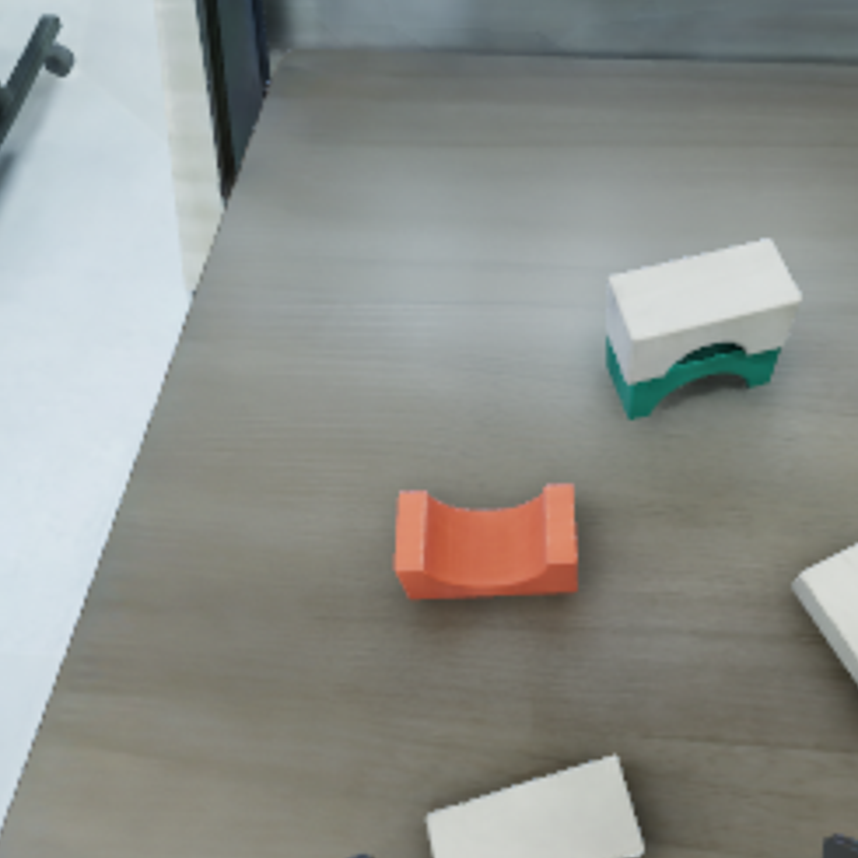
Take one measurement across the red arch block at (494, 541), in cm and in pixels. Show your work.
Actual span ≈ 5.9 cm
Opposite edges: (396, 546), (573, 538)
Span in pixels = √((573 − 396)² + (546 − 538)²) = 177 px
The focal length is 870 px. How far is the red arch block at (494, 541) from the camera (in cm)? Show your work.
Distance = focal length × actual span ÷ span in pixels = 870 × 5.9 ÷ 177 = 29.0 cm
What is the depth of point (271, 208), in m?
0.408
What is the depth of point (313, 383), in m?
0.357
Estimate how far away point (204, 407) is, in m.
0.353
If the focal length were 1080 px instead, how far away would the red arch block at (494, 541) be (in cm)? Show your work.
Distance = focal length × actual span ÷ span in pixels = 1080 × 5.9 ÷ 177 = 36.0 cm
